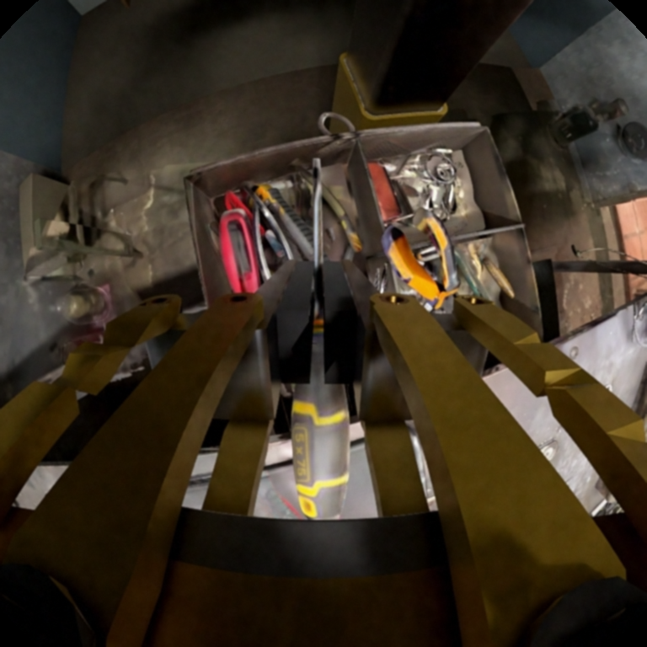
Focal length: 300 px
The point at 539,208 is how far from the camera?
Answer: 115.6 centimeters
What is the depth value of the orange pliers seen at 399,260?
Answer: 22.1 centimeters
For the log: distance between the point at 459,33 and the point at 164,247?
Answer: 124.1 centimeters
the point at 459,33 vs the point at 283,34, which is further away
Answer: the point at 283,34
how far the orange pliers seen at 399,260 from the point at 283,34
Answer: 160.3 centimeters
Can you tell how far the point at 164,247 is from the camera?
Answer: 111.5 centimeters
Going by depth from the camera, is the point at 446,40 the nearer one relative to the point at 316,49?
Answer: yep
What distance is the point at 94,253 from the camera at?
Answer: 86.3 centimeters
